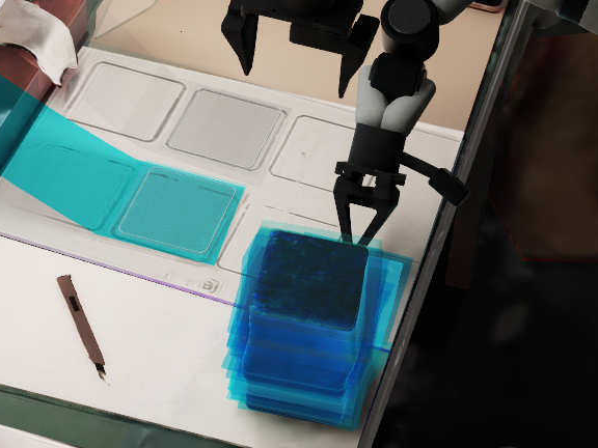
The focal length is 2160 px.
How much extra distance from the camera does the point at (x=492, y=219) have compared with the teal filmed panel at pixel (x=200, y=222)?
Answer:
approx. 1.13 meters
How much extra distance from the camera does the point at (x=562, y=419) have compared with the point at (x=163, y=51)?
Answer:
approx. 0.60 meters
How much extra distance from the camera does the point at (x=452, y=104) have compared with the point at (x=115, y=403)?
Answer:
approx. 0.38 meters
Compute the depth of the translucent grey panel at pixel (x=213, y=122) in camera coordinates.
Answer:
approx. 2.55 meters
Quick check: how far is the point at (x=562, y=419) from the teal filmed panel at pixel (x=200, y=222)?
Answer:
approx. 1.01 meters
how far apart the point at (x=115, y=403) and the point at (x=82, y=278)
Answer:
approx. 0.19 meters
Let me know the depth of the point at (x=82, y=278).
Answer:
approx. 2.36 meters
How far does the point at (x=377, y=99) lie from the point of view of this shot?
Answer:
approx. 2.34 meters
